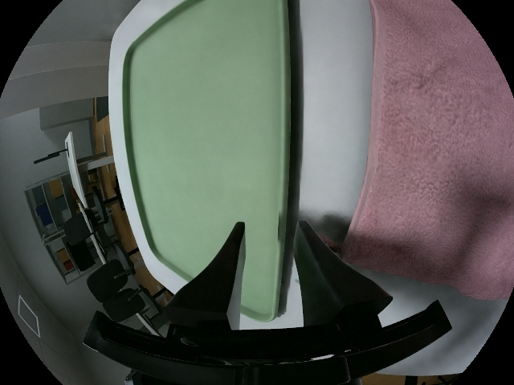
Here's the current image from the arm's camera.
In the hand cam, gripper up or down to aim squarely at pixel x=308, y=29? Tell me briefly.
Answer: Up, in the image.
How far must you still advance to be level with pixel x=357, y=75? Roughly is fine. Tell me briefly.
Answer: 2 cm from the fingertips.
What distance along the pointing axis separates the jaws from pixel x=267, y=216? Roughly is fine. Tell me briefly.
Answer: 3 cm in the pointing direction.
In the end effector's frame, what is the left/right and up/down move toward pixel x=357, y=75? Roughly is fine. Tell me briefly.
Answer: 5 cm right and 10 cm up, roughly.
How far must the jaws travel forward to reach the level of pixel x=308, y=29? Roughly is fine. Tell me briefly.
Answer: Close to 4 cm.
